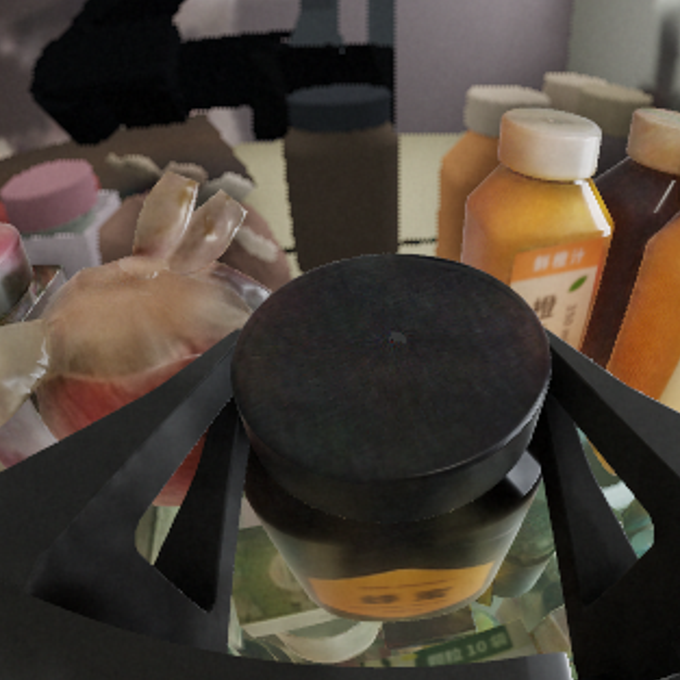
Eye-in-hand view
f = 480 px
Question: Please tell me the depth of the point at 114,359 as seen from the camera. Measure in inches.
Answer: roughly 6.5 inches

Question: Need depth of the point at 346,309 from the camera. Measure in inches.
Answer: roughly 4.2 inches

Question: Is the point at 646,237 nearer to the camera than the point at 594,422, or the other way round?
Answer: the point at 594,422

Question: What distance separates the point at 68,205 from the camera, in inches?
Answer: roughly 7.6 inches

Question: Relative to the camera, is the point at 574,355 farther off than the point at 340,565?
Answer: no

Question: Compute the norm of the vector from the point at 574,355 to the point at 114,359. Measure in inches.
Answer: roughly 5.9 inches

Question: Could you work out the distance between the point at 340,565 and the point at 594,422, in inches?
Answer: roughly 2.7 inches

